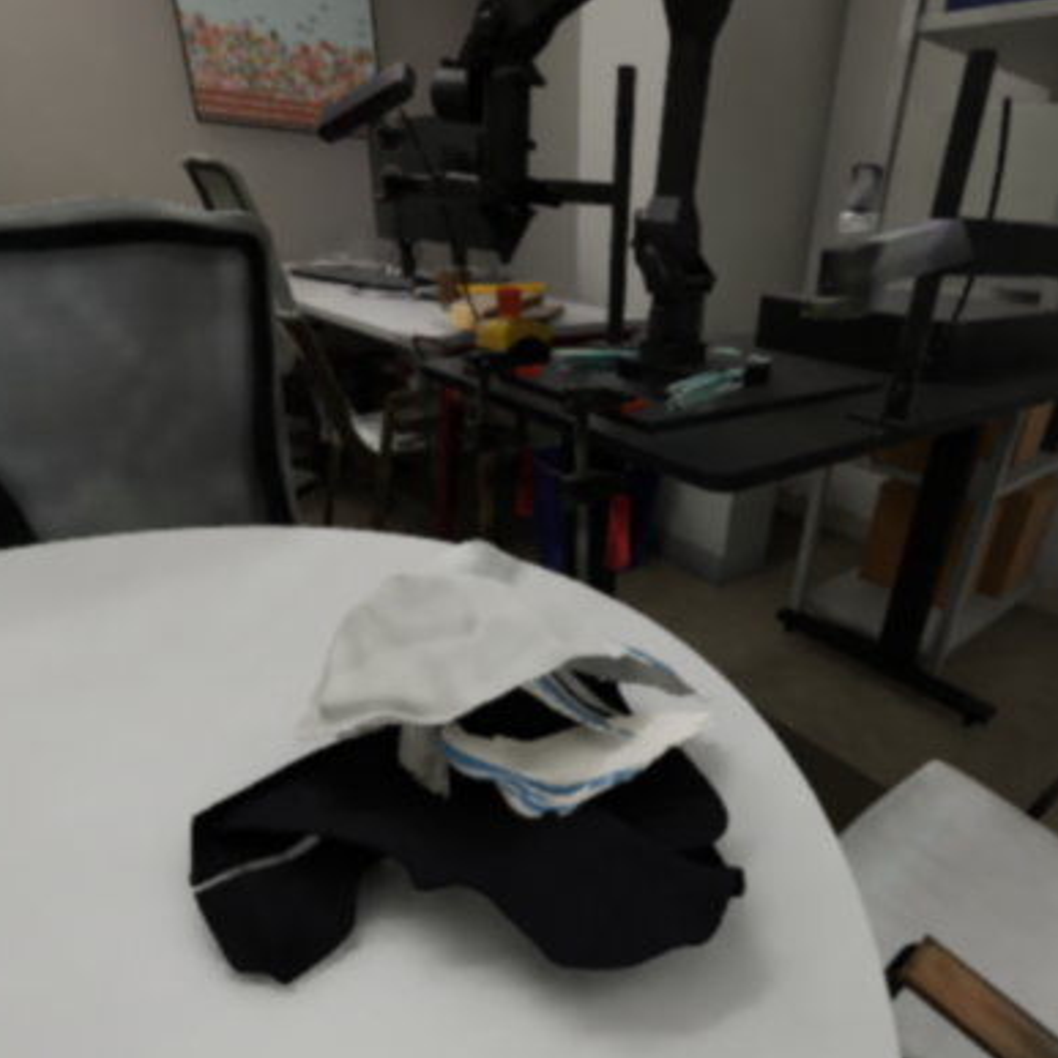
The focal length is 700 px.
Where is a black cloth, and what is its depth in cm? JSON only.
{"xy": [605, 867], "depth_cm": 32.2}
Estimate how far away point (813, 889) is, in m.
0.374
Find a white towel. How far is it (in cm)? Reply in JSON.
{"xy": [466, 652], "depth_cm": 34.0}
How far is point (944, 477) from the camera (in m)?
1.499
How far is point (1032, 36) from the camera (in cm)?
132.7
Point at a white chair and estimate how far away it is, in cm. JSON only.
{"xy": [982, 917], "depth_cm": 72.2}
